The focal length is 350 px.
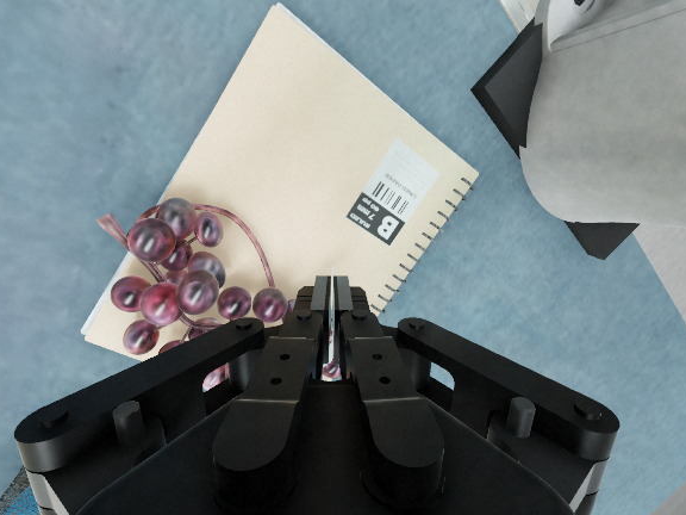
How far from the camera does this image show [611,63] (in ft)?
0.55

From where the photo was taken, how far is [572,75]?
186mm

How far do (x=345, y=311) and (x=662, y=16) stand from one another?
184 mm

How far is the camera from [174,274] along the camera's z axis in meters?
0.19

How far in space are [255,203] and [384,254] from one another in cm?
8.6

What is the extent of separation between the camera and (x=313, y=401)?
0.260 ft

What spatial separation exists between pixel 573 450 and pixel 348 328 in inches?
2.44

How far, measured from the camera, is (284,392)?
73mm

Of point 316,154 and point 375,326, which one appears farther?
point 316,154

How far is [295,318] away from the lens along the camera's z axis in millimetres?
114

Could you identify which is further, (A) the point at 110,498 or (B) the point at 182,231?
(B) the point at 182,231

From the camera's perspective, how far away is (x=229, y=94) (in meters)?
0.18

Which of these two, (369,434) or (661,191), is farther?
(661,191)

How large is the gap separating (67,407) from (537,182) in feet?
0.83

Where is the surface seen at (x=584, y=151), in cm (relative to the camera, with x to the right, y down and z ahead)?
(13.2, -5.8, 19.0)

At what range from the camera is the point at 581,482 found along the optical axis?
68 millimetres

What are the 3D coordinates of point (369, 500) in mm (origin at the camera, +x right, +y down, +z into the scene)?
(4, 40, 57)

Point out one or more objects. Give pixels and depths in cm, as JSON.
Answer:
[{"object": "notebook", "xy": [369, 162], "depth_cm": 20.5}, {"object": "mesh pen cup", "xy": [16, 481], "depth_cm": 20.5}]
